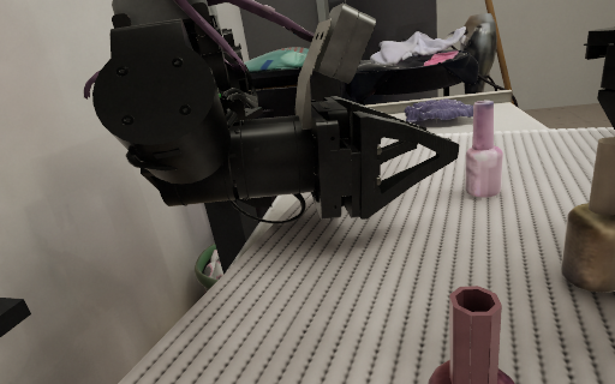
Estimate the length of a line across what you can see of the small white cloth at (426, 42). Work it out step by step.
Actual span: about 29.1 cm
Endpoints: (371, 57), (464, 33)
Span in pixels = sqrt((464 - 371)^2 + (57 - 33)^2) = 96 px
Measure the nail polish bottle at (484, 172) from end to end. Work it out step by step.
Actual span: about 3.8 cm
Endpoints: (484, 150), (484, 198)
Span in pixels = 198 - 150 = 48 px
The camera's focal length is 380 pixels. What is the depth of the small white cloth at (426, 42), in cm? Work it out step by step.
Depth = focal length * actual span / span in pixels = 380 * 29.1 / 96 = 115.2 cm
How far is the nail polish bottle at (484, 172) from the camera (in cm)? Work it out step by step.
Depth = focal length * actual span / span in pixels = 380 * 3.8 / 48 = 30.1 cm
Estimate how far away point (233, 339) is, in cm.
19.5
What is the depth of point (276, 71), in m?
1.150
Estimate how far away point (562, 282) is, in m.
0.198
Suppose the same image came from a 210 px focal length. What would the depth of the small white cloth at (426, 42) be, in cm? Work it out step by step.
Depth = focal length * actual span / span in pixels = 210 * 29.1 / 96 = 63.7 cm
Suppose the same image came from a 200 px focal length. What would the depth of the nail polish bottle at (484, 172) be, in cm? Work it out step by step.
Depth = focal length * actual span / span in pixels = 200 * 3.8 / 48 = 15.8 cm
